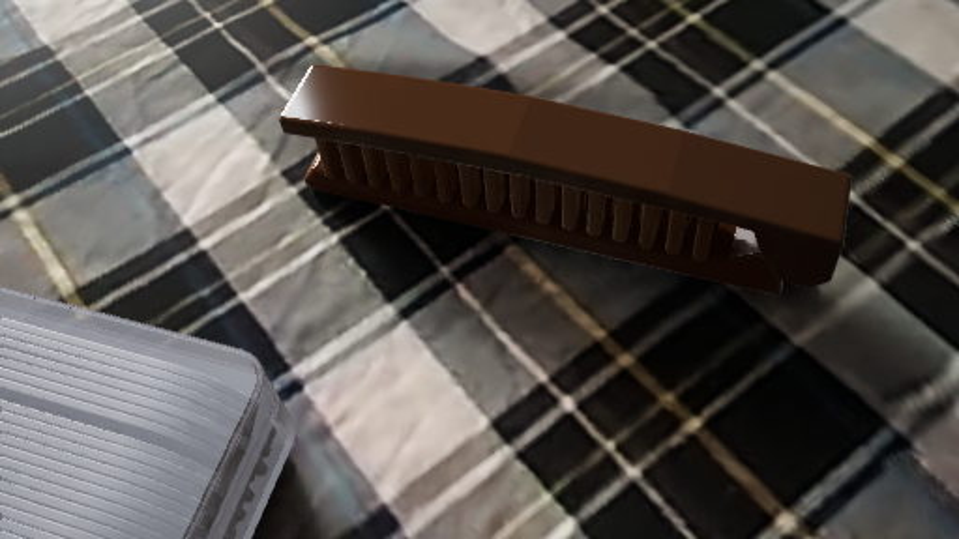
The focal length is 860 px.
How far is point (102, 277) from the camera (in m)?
0.158
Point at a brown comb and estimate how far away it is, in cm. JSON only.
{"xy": [712, 191], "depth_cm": 13.2}
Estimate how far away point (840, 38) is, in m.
0.182
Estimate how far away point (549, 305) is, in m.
0.150
